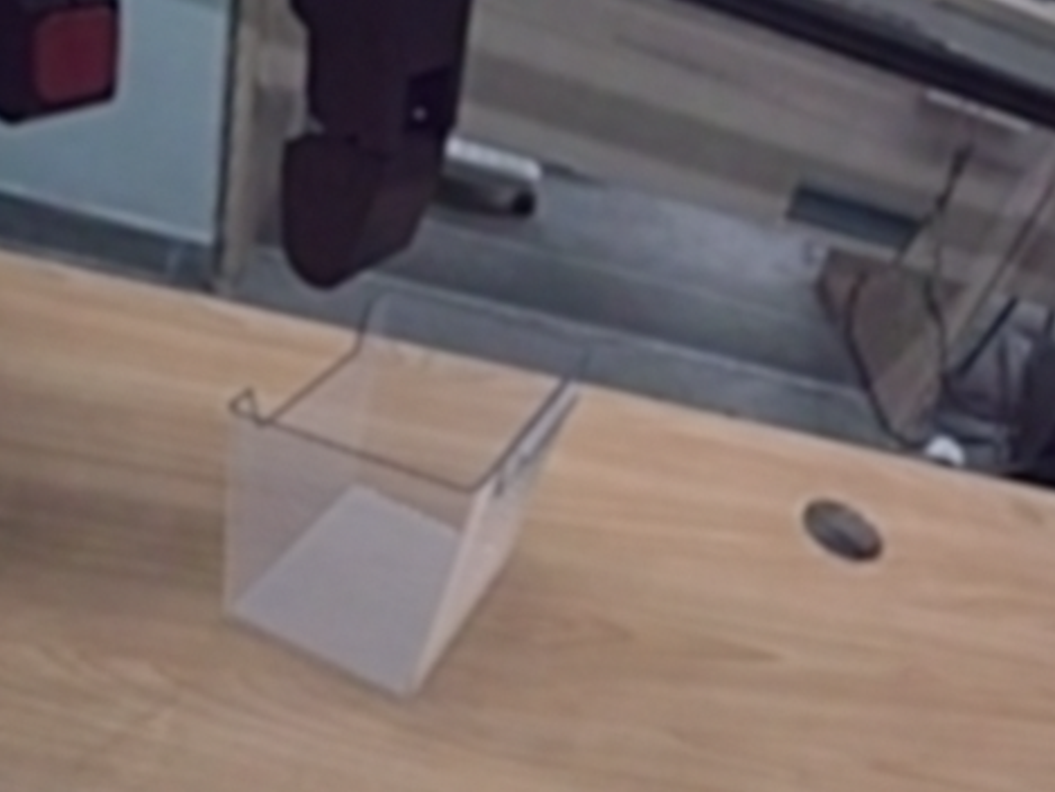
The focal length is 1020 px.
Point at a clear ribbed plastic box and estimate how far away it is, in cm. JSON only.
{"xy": [399, 556], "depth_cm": 33.6}
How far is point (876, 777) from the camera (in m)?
0.43
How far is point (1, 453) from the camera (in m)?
0.41
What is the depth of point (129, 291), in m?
0.51
